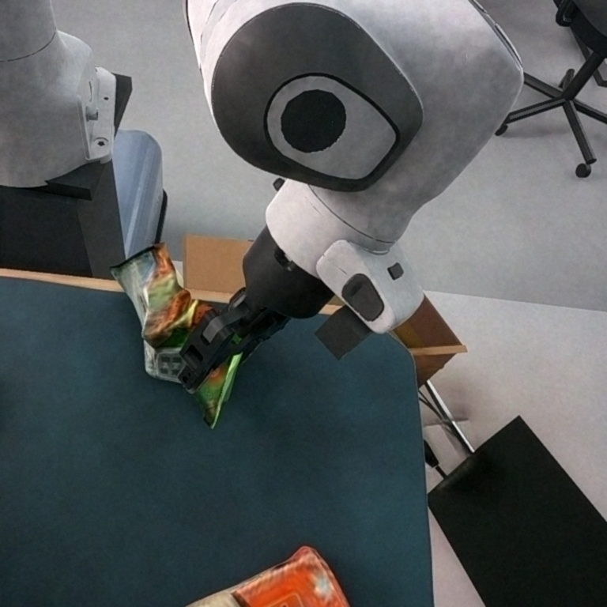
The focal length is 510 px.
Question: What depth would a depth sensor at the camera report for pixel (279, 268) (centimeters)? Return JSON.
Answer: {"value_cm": 36.1}

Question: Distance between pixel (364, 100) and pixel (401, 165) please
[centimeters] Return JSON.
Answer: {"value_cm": 6.0}

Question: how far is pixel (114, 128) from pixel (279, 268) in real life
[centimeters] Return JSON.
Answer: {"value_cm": 39.0}

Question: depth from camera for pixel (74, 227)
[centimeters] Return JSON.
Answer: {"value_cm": 60.8}

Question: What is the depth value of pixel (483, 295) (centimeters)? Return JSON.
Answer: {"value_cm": 161.3}

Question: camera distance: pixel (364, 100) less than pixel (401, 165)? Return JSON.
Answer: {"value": true}

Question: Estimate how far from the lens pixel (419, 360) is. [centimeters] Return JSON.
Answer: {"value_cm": 103.9}

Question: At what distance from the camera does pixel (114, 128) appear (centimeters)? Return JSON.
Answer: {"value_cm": 62.6}

